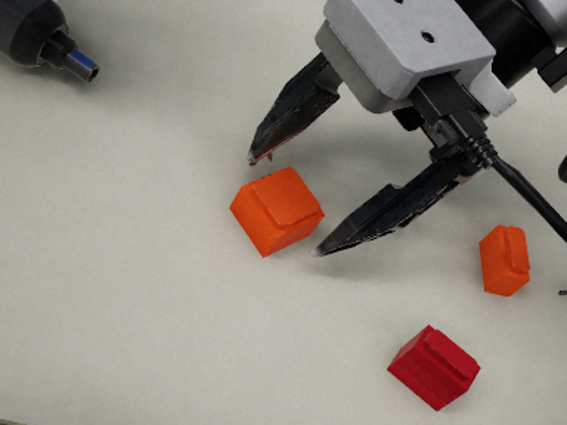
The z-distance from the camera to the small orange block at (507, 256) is 44.7 centimeters.
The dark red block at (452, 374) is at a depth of 38.7 centimeters.
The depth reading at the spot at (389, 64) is 30.0 centimeters.
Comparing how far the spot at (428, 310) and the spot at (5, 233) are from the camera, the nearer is the spot at (5, 233).
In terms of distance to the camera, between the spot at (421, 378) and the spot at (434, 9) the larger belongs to the spot at (421, 378).
